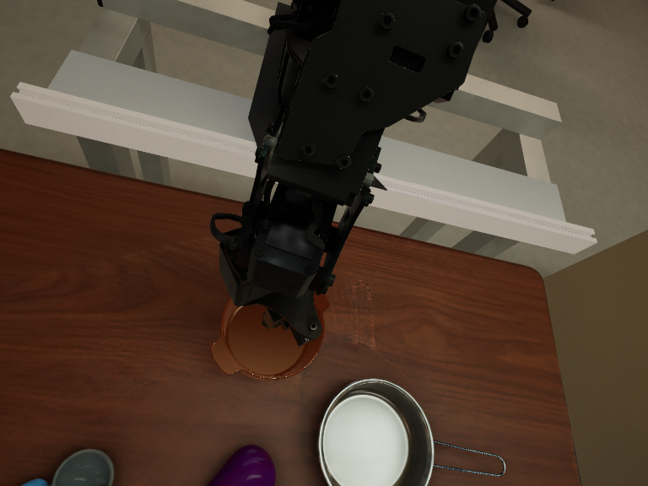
Query: The spot at pixel (317, 130) and the spot at pixel (353, 299): which is further from the camera? Use a full sentence.
Result: Out of the spot at pixel (317, 130) and the spot at pixel (353, 299), the one further from the camera is the spot at pixel (353, 299).
Query: How far away from the viewer does the spot at pixel (353, 239) sit? Use a full sentence.
Result: Seen from the camera, the spot at pixel (353, 239) lies at a depth of 41.9 cm.
Query: Which is closest to the camera between the silver pan near (383, 417) and the spot at pixel (11, 3)? Use a full sentence.
Result: The silver pan near (383, 417) and the spot at pixel (11, 3) differ in depth, and the closer of them is the silver pan near (383, 417).
